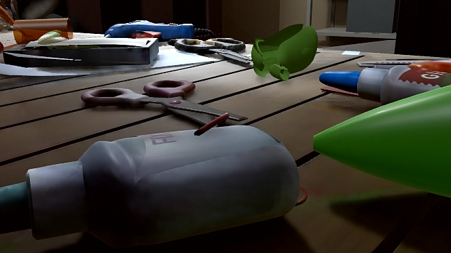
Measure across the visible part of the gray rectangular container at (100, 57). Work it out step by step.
True span ≈ 15.4 cm
Edge pixels: (2, 54), (158, 50)
Span in the image = sqrt((158 - 2)^2 + (54 - 50)^2) = 156 px
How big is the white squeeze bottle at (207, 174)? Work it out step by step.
True span ≈ 6.0 cm
Edge pixels: (87, 201), (291, 156)
Span in the image = sqrt((291 - 87)^2 + (201 - 156)^2) = 209 px
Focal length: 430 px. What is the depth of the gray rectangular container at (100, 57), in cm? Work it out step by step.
Depth = focal length * true span / span in the image = 430 * 15.4 / 156 = 42.4 cm
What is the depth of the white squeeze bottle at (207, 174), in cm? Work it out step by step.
Depth = focal length * true span / span in the image = 430 * 6.0 / 209 = 12.3 cm
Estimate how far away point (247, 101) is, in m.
0.29
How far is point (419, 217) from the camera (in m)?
0.15
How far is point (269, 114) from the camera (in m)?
0.26
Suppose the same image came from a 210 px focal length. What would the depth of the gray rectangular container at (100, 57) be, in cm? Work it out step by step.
Depth = focal length * true span / span in the image = 210 * 15.4 / 156 = 20.7 cm
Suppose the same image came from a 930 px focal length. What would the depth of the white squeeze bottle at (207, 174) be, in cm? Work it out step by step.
Depth = focal length * true span / span in the image = 930 * 6.0 / 209 = 26.7 cm
